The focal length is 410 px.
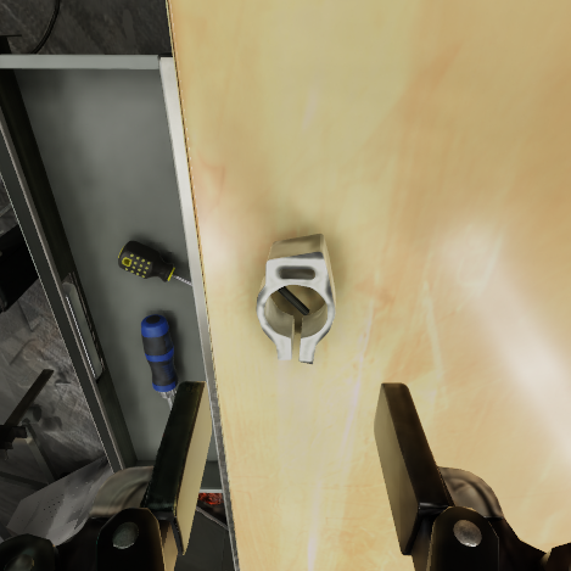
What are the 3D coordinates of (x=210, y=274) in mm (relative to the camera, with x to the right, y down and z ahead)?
(-32, -5, 173)

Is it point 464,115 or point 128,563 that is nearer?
point 128,563

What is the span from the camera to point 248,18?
0.406 feet

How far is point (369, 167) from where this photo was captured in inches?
5.80

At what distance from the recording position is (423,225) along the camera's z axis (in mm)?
159

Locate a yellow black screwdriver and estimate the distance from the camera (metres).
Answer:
(135, 256), 0.455 metres

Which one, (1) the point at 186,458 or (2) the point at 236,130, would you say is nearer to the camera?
(1) the point at 186,458

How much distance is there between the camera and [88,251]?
48.5cm

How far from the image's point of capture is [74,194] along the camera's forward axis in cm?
44.8

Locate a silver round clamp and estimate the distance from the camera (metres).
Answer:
[307,264], 0.150 metres

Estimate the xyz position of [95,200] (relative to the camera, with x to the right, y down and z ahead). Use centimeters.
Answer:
(-20.8, -9.3, 45.1)

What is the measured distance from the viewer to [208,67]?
0.131 m

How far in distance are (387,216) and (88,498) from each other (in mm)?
1505

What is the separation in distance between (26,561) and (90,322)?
50.4 centimetres

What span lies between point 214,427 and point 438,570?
0.264 m

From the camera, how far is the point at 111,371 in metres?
0.591

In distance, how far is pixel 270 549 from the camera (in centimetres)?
30.0

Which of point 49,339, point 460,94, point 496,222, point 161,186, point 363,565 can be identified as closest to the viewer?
point 460,94

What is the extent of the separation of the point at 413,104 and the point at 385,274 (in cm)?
6.6
